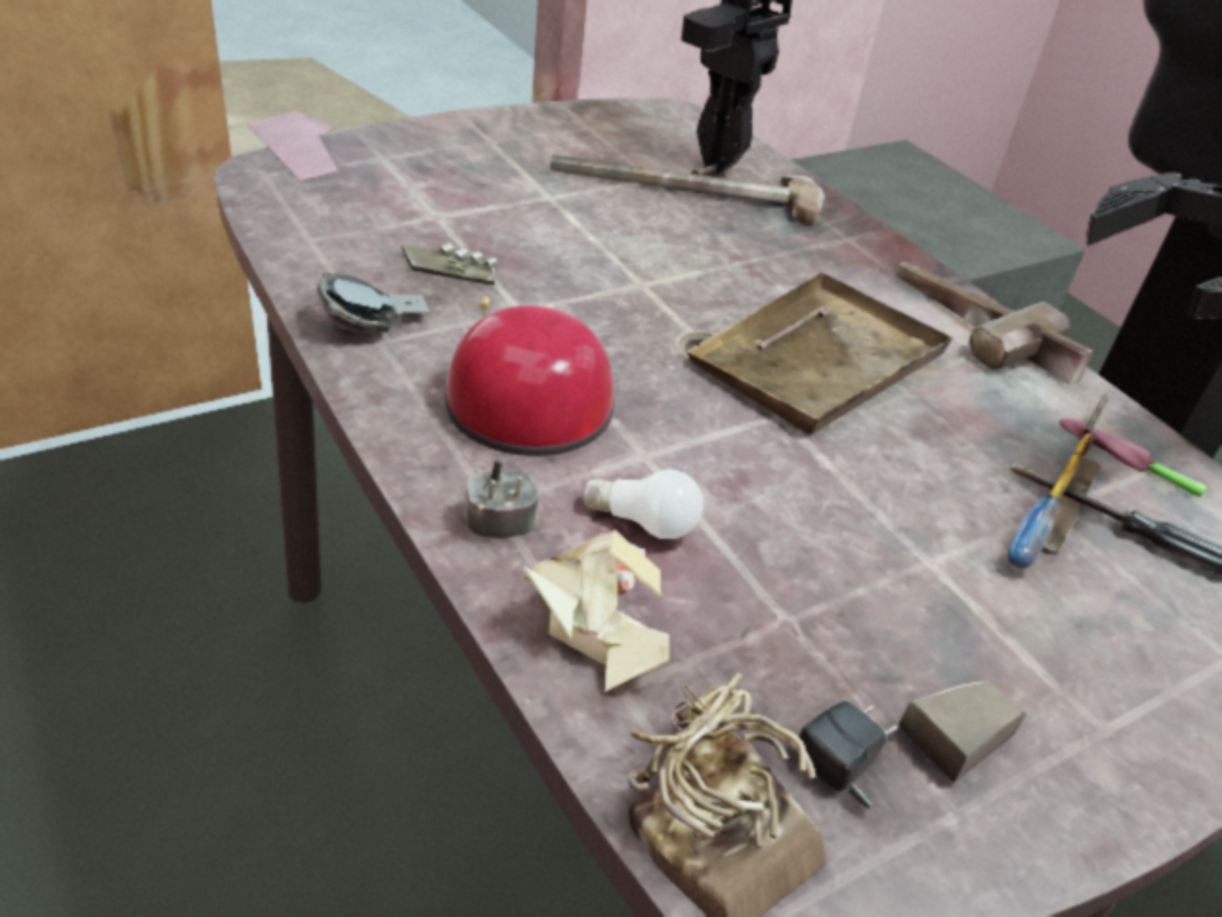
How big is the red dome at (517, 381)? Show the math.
True size ≈ 15.1 cm
Opposite edges: (446, 381), (612, 381)
Apparent size = 612 - 446 = 166 px
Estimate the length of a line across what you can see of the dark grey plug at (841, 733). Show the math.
True size ≈ 4.7 cm
Opposite edges: (821, 711), (870, 765)
Apparent size = √((870 - 821)² + (765 - 711)²) = 73 px
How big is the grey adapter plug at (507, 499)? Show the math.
True size ≈ 5.8 cm
Opposite edges: (466, 496), (538, 502)
Apparent size = √((538 - 466)² + (502 - 496)²) = 72 px
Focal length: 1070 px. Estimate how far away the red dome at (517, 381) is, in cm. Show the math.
Depth = focal length × true size / apparent size = 1070 × 15.1 / 166 = 97.3 cm
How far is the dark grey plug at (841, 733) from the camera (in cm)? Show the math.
Depth = focal length × true size / apparent size = 1070 × 4.7 / 73 = 68.9 cm
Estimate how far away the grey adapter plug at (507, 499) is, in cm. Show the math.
Depth = focal length × true size / apparent size = 1070 × 5.8 / 72 = 86.2 cm
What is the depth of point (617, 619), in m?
0.79
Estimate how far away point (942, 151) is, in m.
2.79
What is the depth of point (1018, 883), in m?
0.69
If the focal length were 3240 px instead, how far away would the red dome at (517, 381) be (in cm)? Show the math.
Depth = focal length × true size / apparent size = 3240 × 15.1 / 166 = 294.7 cm
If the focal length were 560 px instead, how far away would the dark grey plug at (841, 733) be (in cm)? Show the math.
Depth = focal length × true size / apparent size = 560 × 4.7 / 73 = 36.1 cm
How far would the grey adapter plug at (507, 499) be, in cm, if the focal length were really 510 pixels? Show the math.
Depth = focal length × true size / apparent size = 510 × 5.8 / 72 = 41.1 cm
